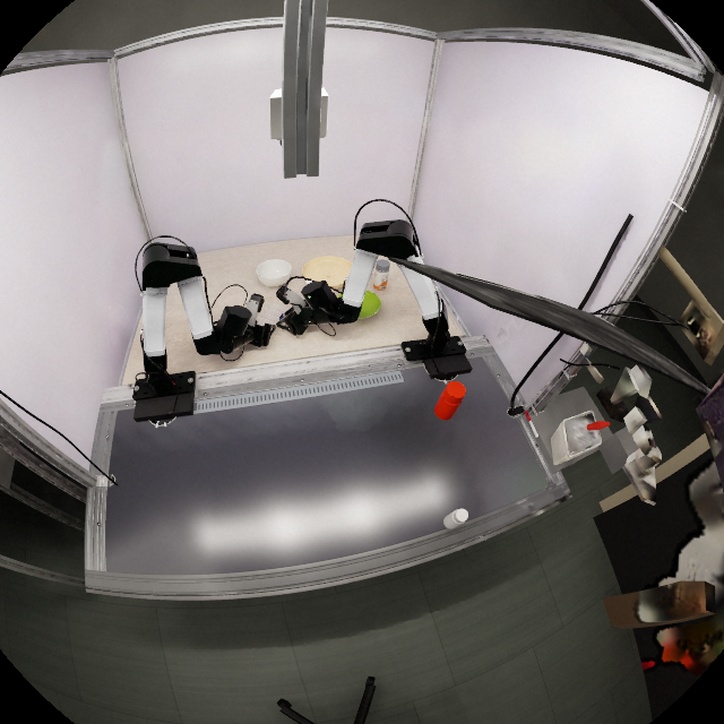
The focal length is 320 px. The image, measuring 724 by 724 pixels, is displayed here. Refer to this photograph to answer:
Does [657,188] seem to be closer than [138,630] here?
Yes

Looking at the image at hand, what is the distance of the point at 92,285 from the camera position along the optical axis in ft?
2.360

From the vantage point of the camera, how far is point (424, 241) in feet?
4.450

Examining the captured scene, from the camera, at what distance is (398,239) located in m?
0.647

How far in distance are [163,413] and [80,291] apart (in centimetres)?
45.6

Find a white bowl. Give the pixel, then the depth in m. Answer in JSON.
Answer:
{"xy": [275, 274], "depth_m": 1.143}

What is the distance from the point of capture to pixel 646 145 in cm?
32.5

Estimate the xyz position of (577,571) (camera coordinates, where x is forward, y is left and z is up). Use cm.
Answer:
(111.8, -110.7, -107.8)

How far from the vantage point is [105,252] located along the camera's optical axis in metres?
0.795

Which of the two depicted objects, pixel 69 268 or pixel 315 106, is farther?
pixel 69 268

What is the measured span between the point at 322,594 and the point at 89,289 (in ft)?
4.652

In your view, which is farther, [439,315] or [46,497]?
[46,497]

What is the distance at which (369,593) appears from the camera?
109.5 centimetres

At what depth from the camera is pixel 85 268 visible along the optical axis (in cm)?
67.6

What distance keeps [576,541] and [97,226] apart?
2.493 meters

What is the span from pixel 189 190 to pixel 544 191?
129.4 centimetres

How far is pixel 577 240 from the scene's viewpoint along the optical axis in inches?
22.92

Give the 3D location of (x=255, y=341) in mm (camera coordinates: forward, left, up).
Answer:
(883, 308, 60)

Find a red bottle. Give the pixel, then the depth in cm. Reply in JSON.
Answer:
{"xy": [453, 399], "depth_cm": 73.7}

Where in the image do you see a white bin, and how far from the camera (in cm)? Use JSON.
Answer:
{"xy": [570, 433], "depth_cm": 67.7}
